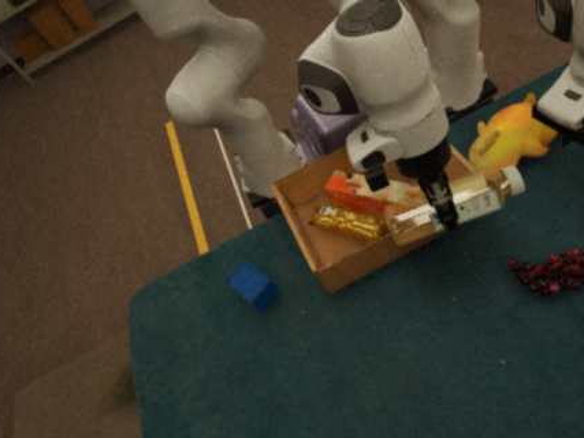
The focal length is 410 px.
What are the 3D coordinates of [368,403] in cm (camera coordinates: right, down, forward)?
(13.6, 32.7, 73.3)

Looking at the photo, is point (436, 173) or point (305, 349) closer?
point (436, 173)

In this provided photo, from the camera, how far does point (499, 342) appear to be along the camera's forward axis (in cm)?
72.1

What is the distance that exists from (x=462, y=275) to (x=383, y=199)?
0.213 meters

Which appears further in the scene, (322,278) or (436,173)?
(322,278)

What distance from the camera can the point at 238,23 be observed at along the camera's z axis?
0.784 m

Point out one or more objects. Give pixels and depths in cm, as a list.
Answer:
- blue rectangular block [242,279]: 87.9 cm
- golden snack packet [342,222]: 88.7 cm

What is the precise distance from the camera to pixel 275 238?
988 mm

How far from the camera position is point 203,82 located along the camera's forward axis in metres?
0.749

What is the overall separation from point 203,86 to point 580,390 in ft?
2.642

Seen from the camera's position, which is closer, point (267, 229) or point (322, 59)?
point (322, 59)

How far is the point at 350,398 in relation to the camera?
745mm

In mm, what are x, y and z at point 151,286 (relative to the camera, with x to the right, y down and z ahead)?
(-352, 169, 1026)

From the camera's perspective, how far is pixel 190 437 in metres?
0.796

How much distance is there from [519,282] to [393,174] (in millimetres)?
358

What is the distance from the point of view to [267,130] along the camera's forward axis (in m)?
0.911

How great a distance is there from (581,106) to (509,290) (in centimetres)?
35.8

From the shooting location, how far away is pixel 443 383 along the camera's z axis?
713 millimetres
